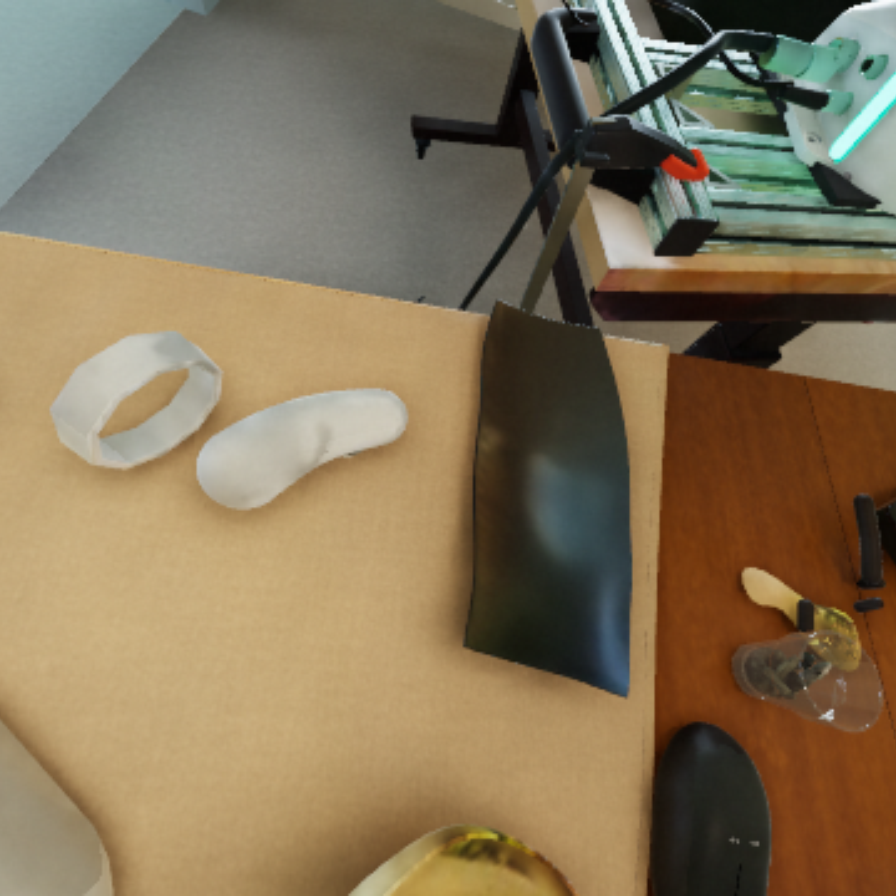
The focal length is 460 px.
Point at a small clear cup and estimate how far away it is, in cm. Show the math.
Location: (849, 710)
Opposite edges: (796, 714), (825, 629)
Apparent size = √((825 − 796)² + (714 − 629)²) = 90 px
True size ≈ 5.1 cm
Distance = focal length × true size ÷ apparent size = 460 × 5.1 ÷ 90 = 26.1 cm
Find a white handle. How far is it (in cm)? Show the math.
Location: (277, 439)
Opposite edges: (201, 486), (392, 394)
Apparent size = √((392 − 201)² + (486 − 394)²) = 212 px
True size ≈ 12.4 cm
Distance = focal length × true size ÷ apparent size = 460 × 12.4 ÷ 212 = 26.9 cm
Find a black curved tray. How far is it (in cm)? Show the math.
Location: (548, 528)
Opposite edges: (472, 493), (629, 502)
Apparent size = √((629 − 472)² + (502 − 493)²) = 157 px
True size ≈ 11.2 cm
Distance = focal length × true size ÷ apparent size = 460 × 11.2 ÷ 157 = 32.8 cm
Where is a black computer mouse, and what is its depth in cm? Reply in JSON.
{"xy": [705, 852], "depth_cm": 24.5}
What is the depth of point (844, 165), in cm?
41.6
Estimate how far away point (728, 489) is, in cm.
37.0
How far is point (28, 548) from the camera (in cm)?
26.9
